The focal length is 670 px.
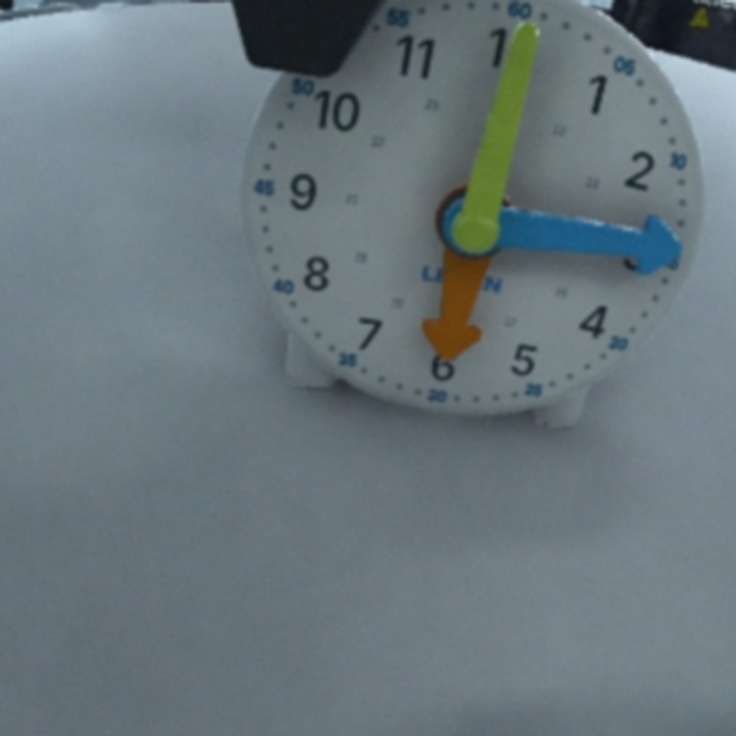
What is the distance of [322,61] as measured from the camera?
9.7 cm

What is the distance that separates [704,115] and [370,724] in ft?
1.021

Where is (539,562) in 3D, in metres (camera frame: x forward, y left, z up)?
(0.127, -0.034, -0.039)

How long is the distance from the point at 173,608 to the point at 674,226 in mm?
121

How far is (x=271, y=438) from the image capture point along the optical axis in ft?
0.469

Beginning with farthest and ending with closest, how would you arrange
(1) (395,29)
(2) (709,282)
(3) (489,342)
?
(2) (709,282) > (3) (489,342) > (1) (395,29)

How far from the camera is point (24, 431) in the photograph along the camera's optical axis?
0.139 meters

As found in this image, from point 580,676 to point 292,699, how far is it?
54 millimetres

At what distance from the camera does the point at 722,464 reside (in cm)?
14.8

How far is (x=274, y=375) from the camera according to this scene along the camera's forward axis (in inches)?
6.08

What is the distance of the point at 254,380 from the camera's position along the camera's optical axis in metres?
0.153

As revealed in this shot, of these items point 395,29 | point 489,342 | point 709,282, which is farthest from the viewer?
point 709,282

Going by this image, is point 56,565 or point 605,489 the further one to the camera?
point 605,489

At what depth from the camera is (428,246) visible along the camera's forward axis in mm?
131

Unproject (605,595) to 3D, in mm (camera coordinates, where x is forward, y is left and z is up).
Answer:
(123, -47, -45)

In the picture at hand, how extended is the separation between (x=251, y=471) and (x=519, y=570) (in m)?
0.058

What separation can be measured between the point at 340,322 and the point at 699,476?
9.1 cm

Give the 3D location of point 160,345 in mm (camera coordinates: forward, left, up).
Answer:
(158, 50, 6)

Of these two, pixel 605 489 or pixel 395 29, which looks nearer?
pixel 395 29

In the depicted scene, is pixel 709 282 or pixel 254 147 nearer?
pixel 254 147

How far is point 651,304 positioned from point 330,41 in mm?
82

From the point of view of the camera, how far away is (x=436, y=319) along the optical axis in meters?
0.137

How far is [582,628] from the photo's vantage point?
0.118m
